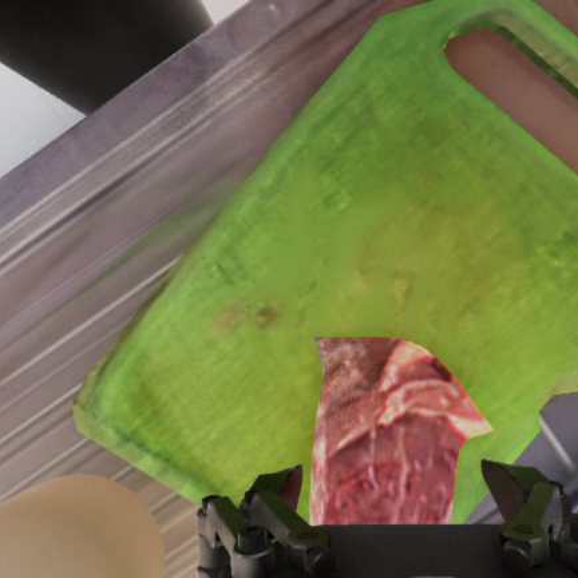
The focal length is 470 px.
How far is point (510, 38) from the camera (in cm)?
23.6
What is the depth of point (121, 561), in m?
0.204
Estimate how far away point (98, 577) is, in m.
0.188
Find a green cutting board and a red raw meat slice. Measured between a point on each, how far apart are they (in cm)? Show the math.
Green cutting board: pixel (529, 277), depth ~ 23.3 cm
Red raw meat slice: pixel (361, 463), depth ~ 22.6 cm
Difference across the image ~ 12.3 cm
Depth difference = 23.3 - 22.6 = 0.7 cm
Straight-line distance = sqrt(difference across the image**2 + depth difference**2) = sqrt(12.3**2 + 0.7**2) = 12.3 cm
